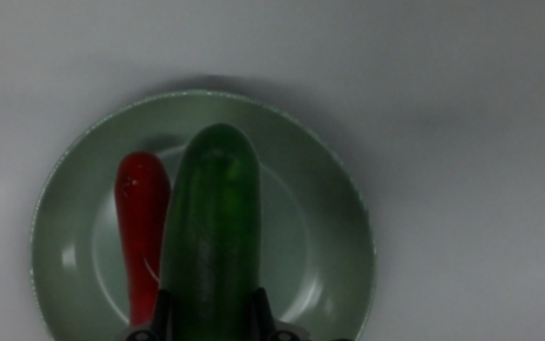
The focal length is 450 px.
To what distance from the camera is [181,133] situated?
26.4 cm

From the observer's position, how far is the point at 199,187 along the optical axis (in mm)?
190

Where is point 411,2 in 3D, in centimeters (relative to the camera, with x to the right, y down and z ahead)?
(7.7, -9.9, 26.8)

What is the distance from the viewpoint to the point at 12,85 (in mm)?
252

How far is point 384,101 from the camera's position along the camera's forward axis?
10.95 inches

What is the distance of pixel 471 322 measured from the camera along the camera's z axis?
0.313 metres

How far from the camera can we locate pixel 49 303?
0.262 meters

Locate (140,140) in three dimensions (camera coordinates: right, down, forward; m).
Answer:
(-0.081, -0.019, 0.261)

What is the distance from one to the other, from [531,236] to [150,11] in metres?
0.265

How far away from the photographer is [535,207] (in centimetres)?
30.1

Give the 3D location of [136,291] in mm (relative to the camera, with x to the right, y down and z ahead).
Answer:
(-74, 62, 238)

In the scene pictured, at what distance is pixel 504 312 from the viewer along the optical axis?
0.314 meters

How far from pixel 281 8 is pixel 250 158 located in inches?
4.34

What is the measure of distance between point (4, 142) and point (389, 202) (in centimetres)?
24.0

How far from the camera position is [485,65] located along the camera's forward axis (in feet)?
0.918
